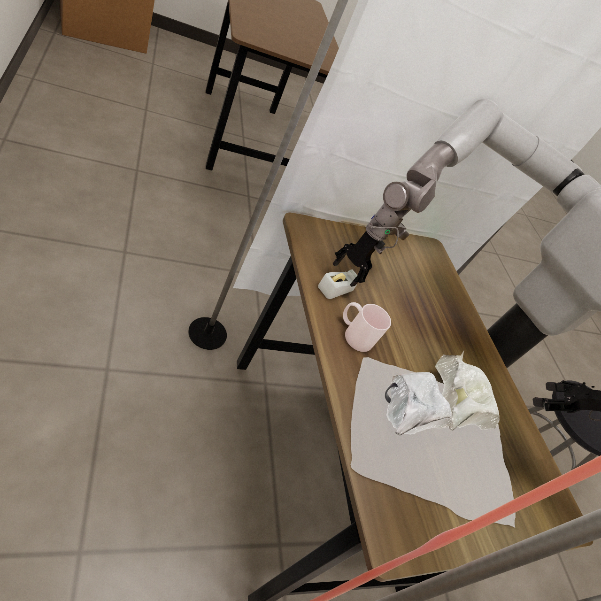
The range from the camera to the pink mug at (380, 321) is 122 cm.
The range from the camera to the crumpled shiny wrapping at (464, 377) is 114 cm.
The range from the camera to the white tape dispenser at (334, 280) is 127 cm.
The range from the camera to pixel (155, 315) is 196 cm.
